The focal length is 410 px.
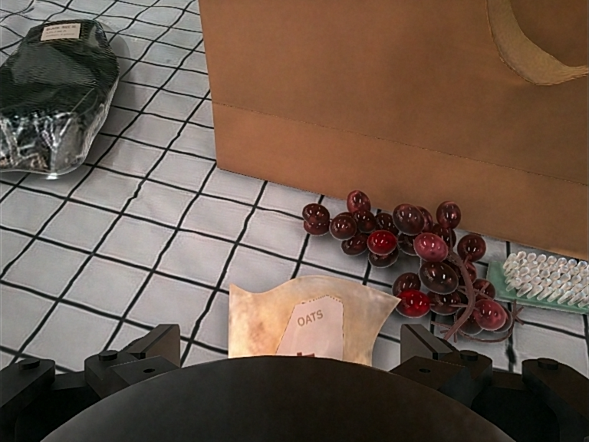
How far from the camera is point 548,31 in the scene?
20.4 centimetres

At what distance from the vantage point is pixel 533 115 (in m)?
0.239

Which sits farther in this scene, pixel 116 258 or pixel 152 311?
pixel 116 258

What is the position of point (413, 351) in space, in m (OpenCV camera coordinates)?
(0.041, 0.045, 0.142)

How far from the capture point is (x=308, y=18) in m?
0.248

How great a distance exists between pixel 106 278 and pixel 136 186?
86mm

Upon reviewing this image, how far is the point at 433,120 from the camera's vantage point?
0.869 feet

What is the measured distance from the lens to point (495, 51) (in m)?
0.221

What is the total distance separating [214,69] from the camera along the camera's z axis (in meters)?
0.290

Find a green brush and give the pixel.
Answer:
[557, 293]

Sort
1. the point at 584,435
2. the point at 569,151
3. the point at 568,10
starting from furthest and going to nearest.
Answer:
the point at 569,151, the point at 568,10, the point at 584,435

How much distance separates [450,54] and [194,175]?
0.212m

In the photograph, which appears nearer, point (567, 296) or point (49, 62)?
point (567, 296)

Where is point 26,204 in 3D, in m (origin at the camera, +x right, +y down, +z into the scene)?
(-0.210, -0.013, 0.323)

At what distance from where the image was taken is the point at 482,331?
265mm

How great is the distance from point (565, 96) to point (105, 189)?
32.2cm

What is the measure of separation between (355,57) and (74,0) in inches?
17.64

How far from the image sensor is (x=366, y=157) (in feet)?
0.985
